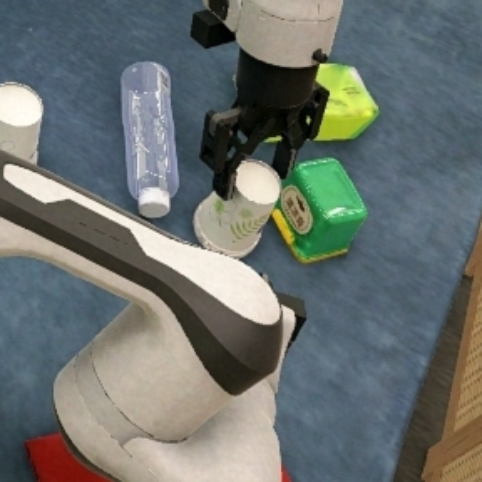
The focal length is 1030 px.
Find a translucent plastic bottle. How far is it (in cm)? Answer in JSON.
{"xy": [141, 91], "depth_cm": 110.8}
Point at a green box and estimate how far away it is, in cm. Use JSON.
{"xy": [325, 213], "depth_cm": 107.9}
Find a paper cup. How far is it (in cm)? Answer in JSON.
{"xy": [251, 189], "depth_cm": 103.5}
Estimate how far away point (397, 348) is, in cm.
110.8
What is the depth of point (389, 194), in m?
1.219
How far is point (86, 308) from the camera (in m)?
1.011
